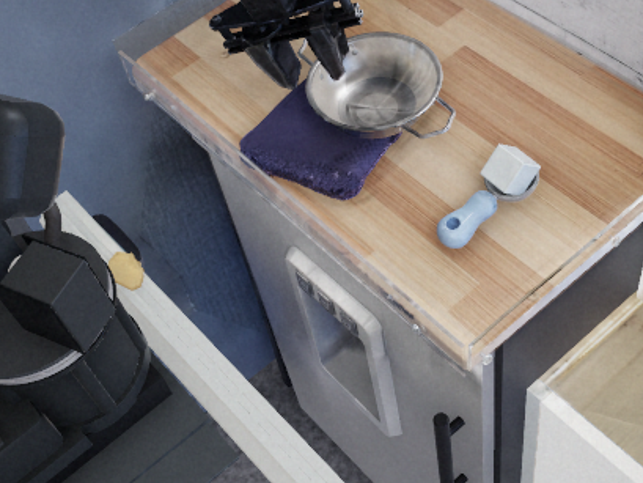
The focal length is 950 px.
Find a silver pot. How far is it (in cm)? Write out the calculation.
Location: (373, 85)
Edge pixels: (304, 85), (441, 85)
Size in pixels = 441 - 304 = 137 px
Physical size ≈ 9.7 cm
Distance from the camera = focal length · physical size / size in pixels = 950 · 9.7 / 137 = 67.3 cm
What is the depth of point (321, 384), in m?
1.04
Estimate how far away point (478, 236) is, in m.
0.64
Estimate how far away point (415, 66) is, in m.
0.70
